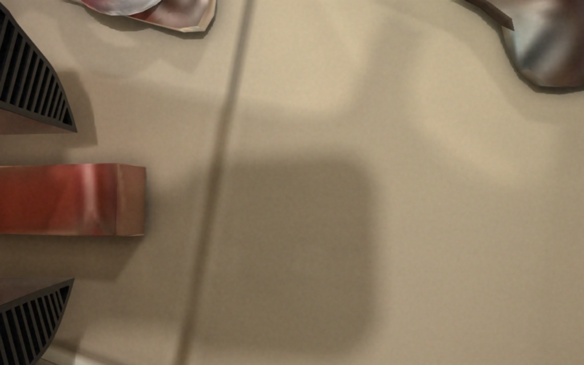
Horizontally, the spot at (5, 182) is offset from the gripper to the left.
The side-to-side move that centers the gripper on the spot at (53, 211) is 2 millimeters to the right.
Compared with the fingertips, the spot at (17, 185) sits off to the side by 11 millimeters to the left.
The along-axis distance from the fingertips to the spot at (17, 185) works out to 11 millimeters.
